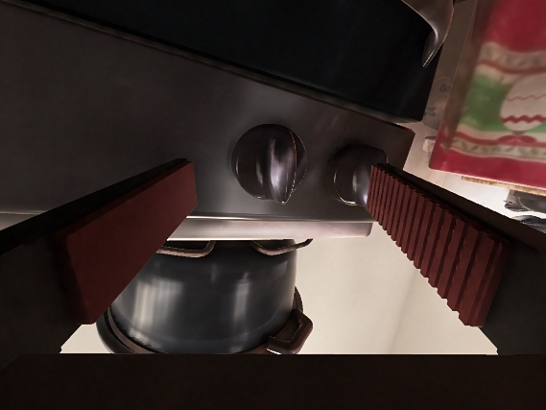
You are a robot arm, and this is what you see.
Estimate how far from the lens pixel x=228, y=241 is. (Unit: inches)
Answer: 10.6in
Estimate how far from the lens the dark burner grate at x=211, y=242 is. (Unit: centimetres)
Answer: 24.7cm
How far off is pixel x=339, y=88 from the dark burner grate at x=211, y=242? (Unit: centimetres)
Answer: 17.7cm
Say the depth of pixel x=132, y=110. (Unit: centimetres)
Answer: 12.0cm
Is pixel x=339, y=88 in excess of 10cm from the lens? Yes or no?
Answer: yes
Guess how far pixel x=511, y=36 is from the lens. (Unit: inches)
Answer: 17.6in
